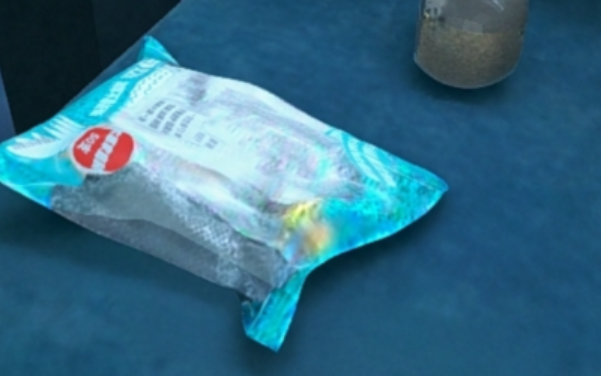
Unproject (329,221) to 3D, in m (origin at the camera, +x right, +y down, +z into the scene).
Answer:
(0.017, 0.019, 0.490)

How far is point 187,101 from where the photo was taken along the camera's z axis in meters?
0.534

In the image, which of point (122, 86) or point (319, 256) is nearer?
point (319, 256)

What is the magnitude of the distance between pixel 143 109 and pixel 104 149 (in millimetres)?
42

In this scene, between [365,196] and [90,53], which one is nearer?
[365,196]

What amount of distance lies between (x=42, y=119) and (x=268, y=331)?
0.599 meters

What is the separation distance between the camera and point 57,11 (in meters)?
0.832

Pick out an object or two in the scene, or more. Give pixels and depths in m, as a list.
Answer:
- clear jar (478, 44): 0.582 m

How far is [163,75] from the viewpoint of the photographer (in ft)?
1.840

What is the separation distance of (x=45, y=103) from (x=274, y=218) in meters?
0.540

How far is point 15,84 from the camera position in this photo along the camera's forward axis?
3.107ft

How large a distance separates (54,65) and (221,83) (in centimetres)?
39.5

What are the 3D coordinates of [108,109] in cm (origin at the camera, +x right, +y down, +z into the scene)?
(-11.4, -4.7, 52.3)

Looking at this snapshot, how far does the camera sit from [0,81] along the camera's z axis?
1264 millimetres

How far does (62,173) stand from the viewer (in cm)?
49.3

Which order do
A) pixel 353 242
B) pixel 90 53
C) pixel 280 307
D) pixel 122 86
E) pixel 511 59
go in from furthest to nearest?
pixel 90 53, pixel 511 59, pixel 122 86, pixel 353 242, pixel 280 307

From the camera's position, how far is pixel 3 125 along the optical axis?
1.207 metres

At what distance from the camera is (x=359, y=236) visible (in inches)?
19.63
